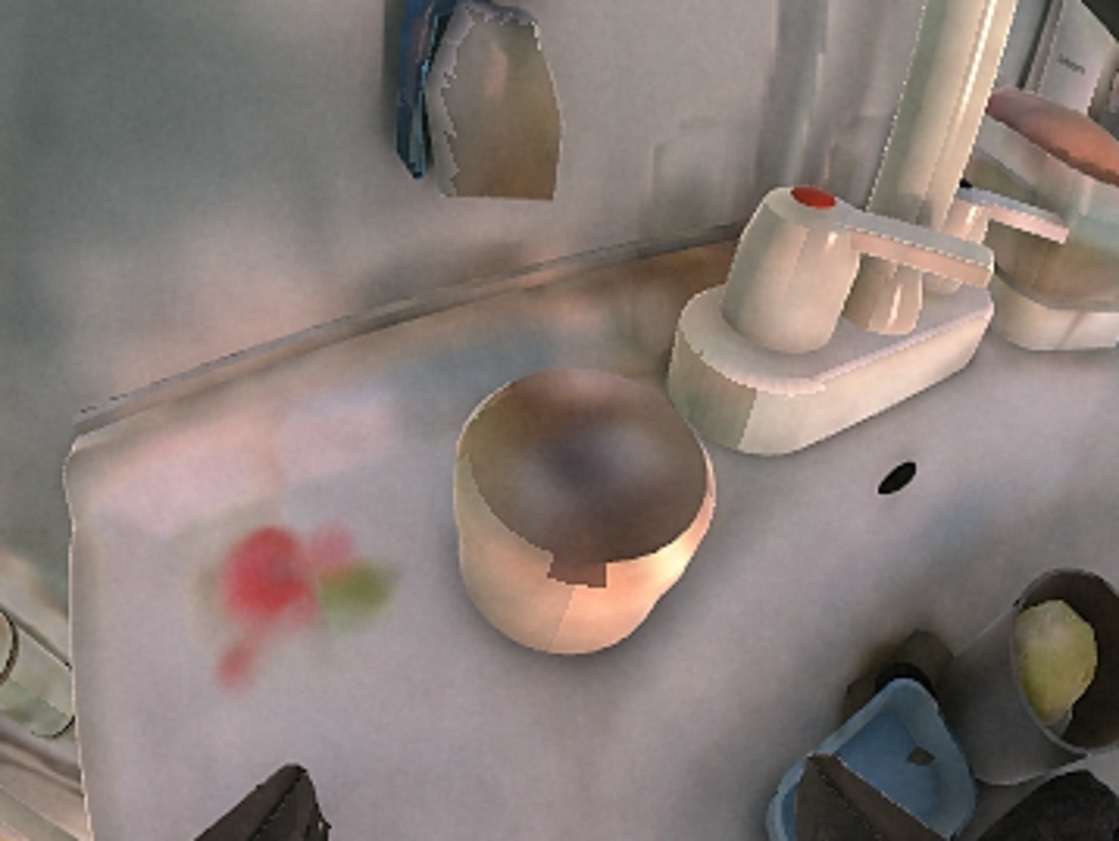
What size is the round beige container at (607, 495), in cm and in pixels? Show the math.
True span ≈ 7.1 cm
Edges: (584, 369), (584, 652)
Apparent span = 652 - 369 = 283 px
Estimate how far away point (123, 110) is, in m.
0.119
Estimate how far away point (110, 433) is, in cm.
17.0
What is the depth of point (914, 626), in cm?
27.1
